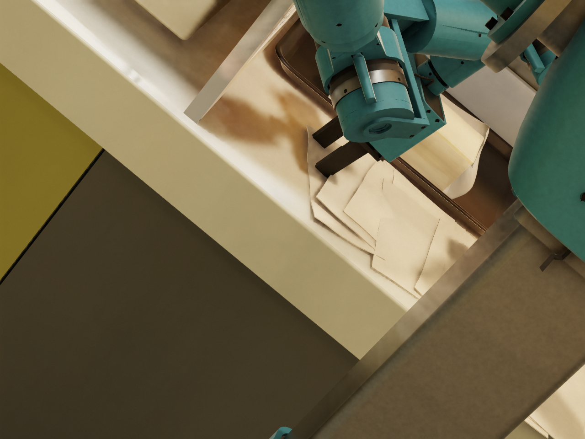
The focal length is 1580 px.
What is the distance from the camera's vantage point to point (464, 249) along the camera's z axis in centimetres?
201.3

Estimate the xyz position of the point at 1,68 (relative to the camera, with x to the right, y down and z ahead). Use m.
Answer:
(-0.342, -0.177, 1.851)

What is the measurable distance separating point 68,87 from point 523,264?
0.698m

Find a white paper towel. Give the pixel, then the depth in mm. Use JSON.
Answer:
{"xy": [400, 250], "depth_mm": 1887}

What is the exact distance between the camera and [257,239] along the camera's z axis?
1824mm

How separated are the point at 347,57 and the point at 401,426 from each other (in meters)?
0.375

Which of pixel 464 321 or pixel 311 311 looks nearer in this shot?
pixel 464 321

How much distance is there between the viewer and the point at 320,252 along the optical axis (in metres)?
1.810

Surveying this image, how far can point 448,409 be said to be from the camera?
1.382 m

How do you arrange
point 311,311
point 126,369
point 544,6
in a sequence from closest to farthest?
point 544,6 → point 311,311 → point 126,369

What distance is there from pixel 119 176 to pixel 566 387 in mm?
596

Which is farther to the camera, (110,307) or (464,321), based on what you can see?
(110,307)

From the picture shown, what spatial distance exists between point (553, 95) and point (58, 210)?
2.727 ft

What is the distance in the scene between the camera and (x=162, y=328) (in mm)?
1933

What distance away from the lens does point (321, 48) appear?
1.587 metres

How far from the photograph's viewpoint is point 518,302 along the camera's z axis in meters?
1.325

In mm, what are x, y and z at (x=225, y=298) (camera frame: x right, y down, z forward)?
(-81, 95, 1893)

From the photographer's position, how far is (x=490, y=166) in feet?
7.406
